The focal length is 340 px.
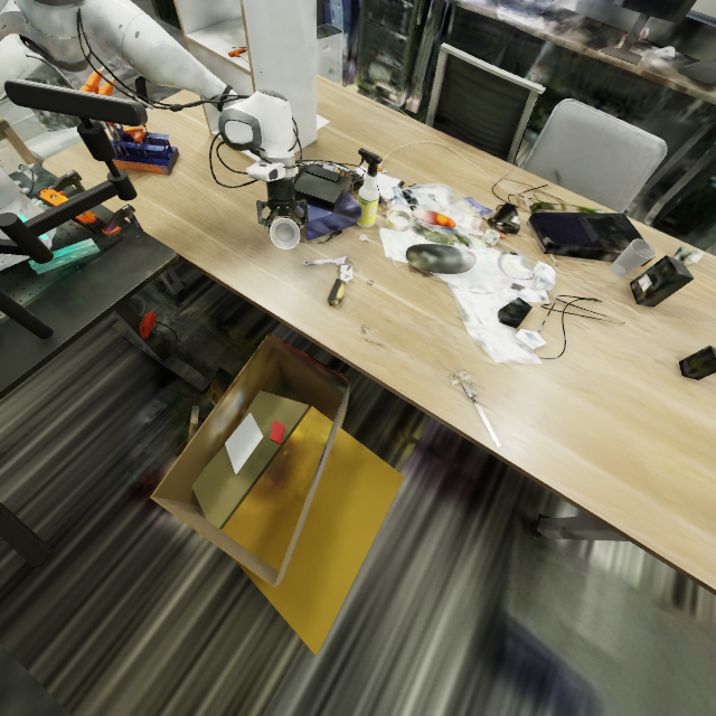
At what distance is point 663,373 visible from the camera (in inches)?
42.08

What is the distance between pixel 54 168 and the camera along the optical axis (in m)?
1.199

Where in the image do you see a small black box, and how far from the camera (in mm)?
(656, 283), 1123 mm

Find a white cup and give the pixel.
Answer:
(285,227)

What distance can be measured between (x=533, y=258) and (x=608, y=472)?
746 millimetres

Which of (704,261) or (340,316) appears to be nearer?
(340,316)

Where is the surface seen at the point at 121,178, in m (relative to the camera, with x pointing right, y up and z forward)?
(-0.411, 0.312, 0.590)

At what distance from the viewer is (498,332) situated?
42.16 inches

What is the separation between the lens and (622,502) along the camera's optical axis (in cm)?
87.2

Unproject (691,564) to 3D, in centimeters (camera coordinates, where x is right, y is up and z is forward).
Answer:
(80.8, -49.9, 82.2)

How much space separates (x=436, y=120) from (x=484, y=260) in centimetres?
87.9

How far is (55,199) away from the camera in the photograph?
3.101ft

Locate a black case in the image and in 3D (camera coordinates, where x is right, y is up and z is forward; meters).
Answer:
[585,236], at (0.835, 0.445, 1.247)

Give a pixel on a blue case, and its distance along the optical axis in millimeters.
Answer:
(326, 223), 1140 millimeters

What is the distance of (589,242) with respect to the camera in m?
1.236

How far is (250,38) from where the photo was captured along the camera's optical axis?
3.148 ft

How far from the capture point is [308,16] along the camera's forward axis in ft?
3.490

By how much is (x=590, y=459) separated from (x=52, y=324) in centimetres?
141.2

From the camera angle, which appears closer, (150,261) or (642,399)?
(150,261)

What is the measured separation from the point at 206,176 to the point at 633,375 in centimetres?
160.6

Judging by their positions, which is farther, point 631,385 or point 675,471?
point 631,385
